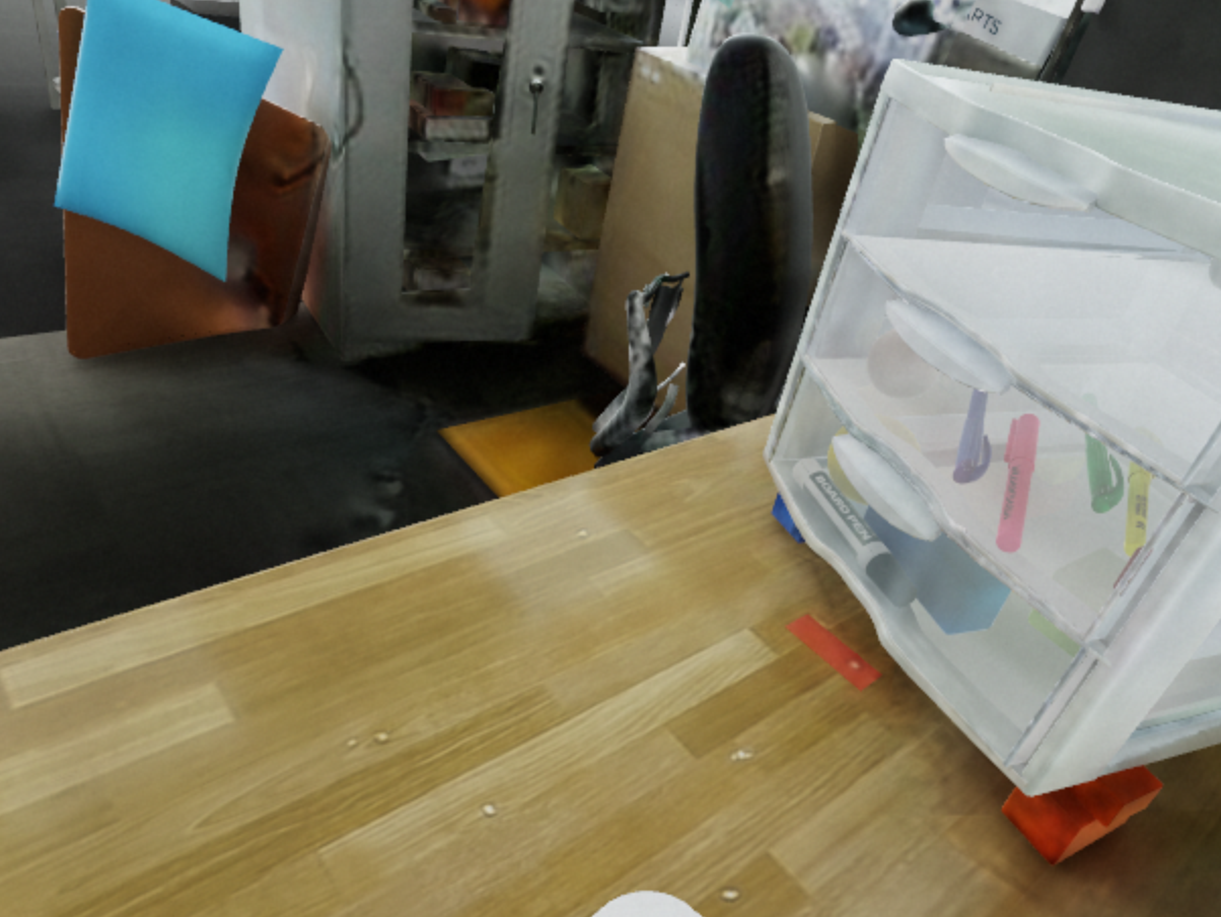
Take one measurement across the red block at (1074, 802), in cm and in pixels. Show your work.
Physical size ≈ 6.3 cm
Opposite edges: (1022, 834), (1134, 767)
Apparent size = sqrt((1134 - 1022)^2 + (834 - 767)^2) = 131 px
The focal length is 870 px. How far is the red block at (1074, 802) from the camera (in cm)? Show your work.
Depth = focal length * physical size / apparent size = 870 * 6.3 / 131 = 41.8 cm
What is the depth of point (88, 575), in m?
1.44
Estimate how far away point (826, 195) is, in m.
1.82
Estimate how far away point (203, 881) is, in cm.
34.5
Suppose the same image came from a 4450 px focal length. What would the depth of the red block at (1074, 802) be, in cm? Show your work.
Depth = focal length * physical size / apparent size = 4450 * 6.3 / 131 = 214.0 cm
